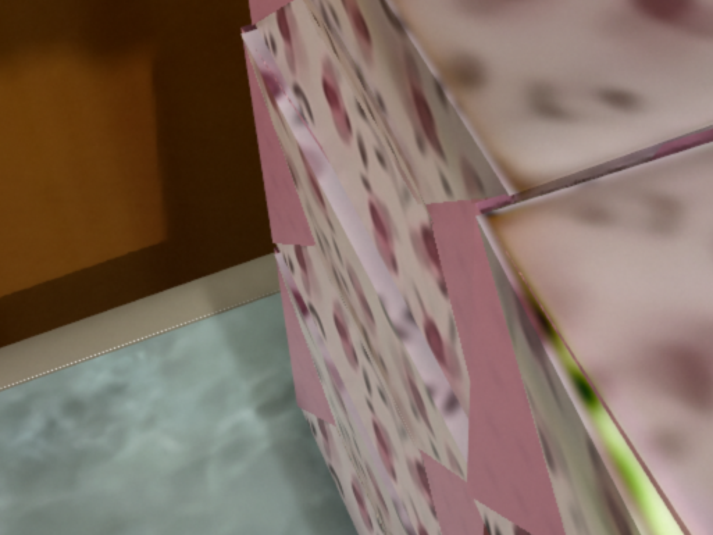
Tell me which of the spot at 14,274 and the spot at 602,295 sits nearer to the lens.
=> The spot at 602,295.
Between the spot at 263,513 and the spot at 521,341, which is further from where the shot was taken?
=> The spot at 263,513.
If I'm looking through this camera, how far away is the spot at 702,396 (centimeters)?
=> 15.8 cm.
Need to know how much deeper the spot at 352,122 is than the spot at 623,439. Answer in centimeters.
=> 9.4 cm.
